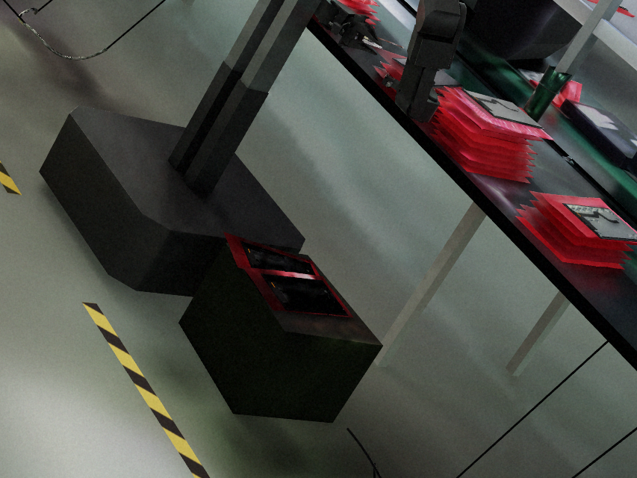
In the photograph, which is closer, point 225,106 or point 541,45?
point 225,106

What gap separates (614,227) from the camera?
12.567 feet

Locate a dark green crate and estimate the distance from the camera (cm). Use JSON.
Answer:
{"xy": [272, 362], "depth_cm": 384.5}

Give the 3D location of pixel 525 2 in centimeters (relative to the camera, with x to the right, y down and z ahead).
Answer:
(70.8, -80.9, 513.9)

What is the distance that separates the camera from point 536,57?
5406 millimetres

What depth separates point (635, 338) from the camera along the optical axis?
138.96 inches

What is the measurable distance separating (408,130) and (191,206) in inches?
25.48

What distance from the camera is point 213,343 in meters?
4.008

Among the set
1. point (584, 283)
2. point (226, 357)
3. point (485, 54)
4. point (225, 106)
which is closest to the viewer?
point (584, 283)

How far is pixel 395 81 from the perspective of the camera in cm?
394.3

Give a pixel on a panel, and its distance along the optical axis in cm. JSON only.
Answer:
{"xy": [292, 296], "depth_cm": 395.2}

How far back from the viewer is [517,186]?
4049 mm

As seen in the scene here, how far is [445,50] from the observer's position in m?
3.738

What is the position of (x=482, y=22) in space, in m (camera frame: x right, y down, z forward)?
(0.573, -0.758, 5.264)

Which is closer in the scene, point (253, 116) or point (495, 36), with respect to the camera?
point (253, 116)

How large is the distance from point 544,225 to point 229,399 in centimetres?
92.9

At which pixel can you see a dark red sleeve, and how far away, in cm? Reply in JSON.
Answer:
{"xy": [259, 278], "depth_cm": 394.5}

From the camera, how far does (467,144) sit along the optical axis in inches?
156.52

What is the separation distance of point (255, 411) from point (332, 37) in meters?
1.120

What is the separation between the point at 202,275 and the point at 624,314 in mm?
1208
